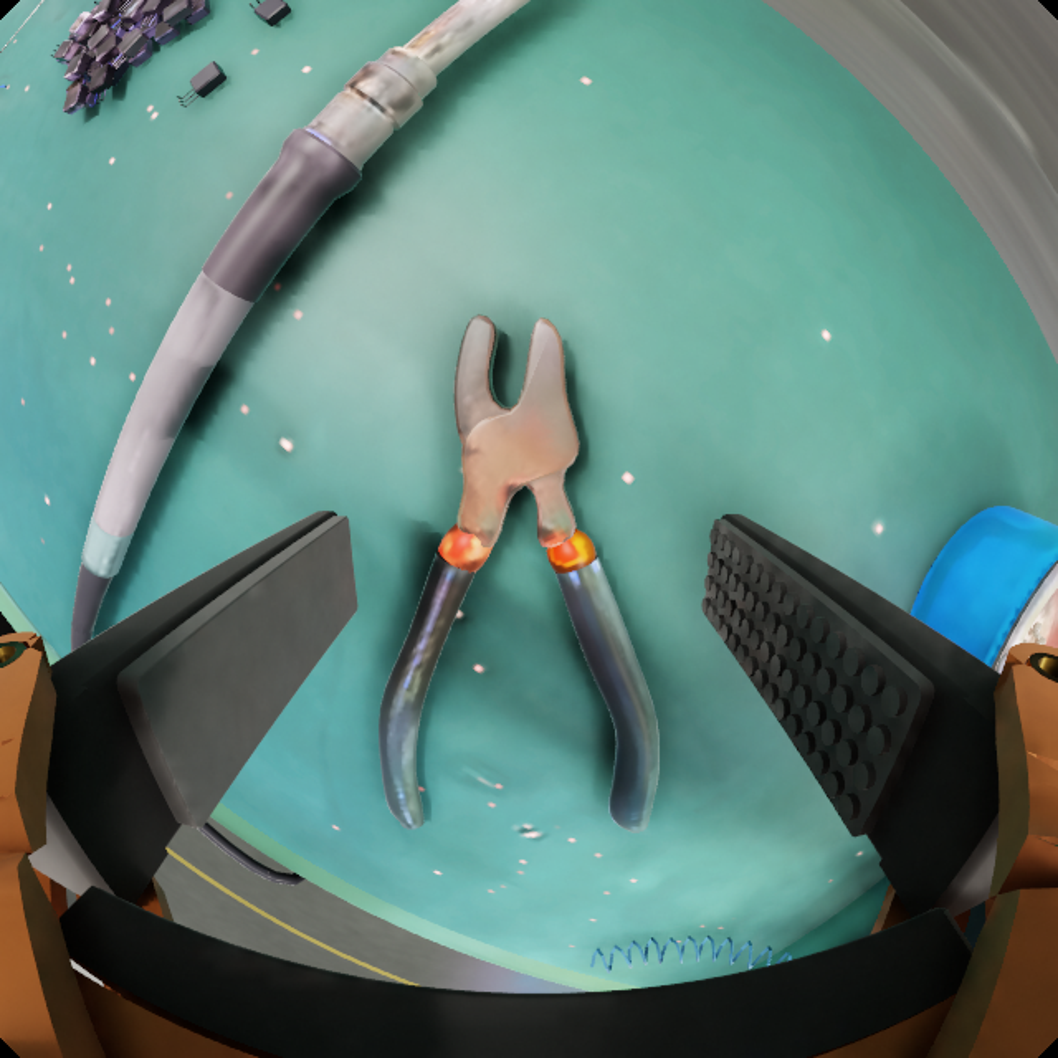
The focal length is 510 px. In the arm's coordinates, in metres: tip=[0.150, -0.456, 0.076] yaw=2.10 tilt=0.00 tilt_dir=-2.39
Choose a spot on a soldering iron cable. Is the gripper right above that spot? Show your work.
Soldering iron cable: pixel (86, 594)
Spot straight below the gripper: (529, 526)
Gap right in the picture ≈ -0.144 m
Gap up in the picture ≈ -0.021 m
Picture right, in the arm's axes = (cos(yaw), sin(yaw)) = (cos(2.10), sin(2.10)) = (-0.505, 0.863)
Picture up, in the arm's axes = (-sin(yaw), cos(yaw)) = (-0.863, -0.505)
Move = gap right * picture right + gap up * picture up = -0.144 * (-0.505, 0.863) + (-0.021) * (-0.863, -0.505) = (0.091, -0.114) m
Goal = tip + move = (0.150, -0.456) + (0.091, -0.114) = (0.241, -0.570) m
Distance to move = sqrt(0.091^2 + (-0.114)^2) = 0.146 m
Lined up (within 0.02 m)? 0.146 >= 0.02, so no
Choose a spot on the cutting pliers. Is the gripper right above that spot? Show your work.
Cutting pliers: pixel (546, 427)
Spot straight below the gripper: (529, 526)
Gap right in the picture ≈ 0.003 m
Gap up in the picture ≈ 0.026 m
Picture right, in the arm's axes = (cos(yaw), sin(yaw)) = (cos(2.10), sin(2.10)) = (-0.505, 0.863)
Picture up, in the arm's axes = (-sin(yaw), cos(yaw)) = (-0.863, -0.505)
Move = gap right * picture right + gap up * picture up = 0.003 * (-0.505, 0.863) + 0.026 * (-0.863, -0.505) = (-0.024, -0.011) m
Goal = tip + move = (0.150, -0.456) + (-0.024, -0.011) = (0.126, -0.467) m
Distance to move = sqrt((-0.024)^2 + (-0.011)^2) = 0.026 m
Lined up (within 0.02 m)? 0.026 >= 0.02, so no
